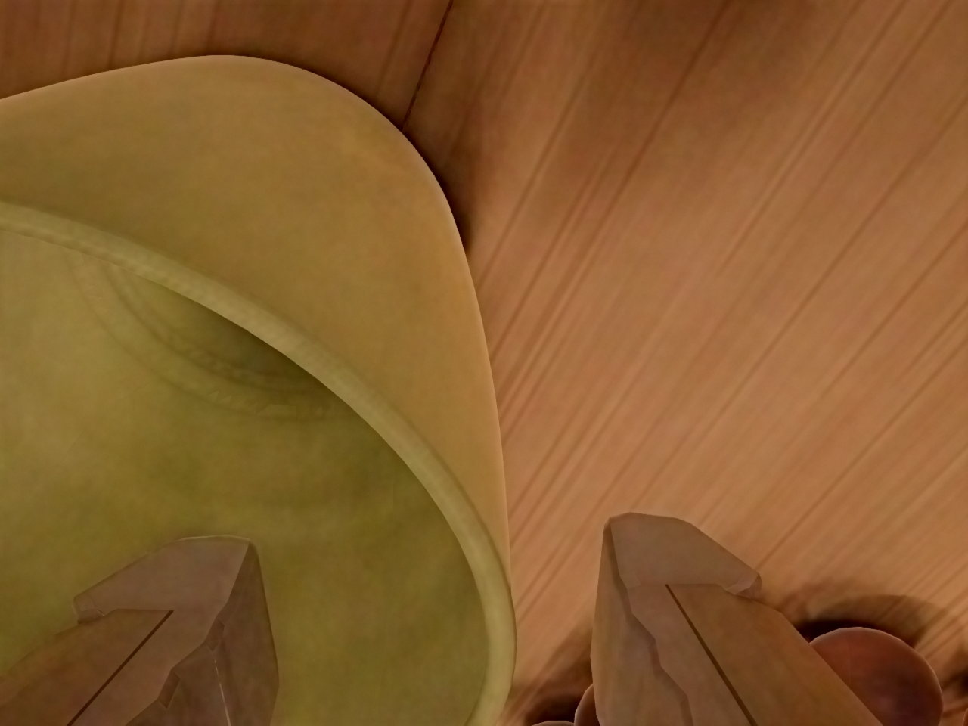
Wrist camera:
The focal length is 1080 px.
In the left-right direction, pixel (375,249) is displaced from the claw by 0.5 cm to the left.
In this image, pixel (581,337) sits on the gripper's right.
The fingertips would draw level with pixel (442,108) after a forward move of 5.3 cm.
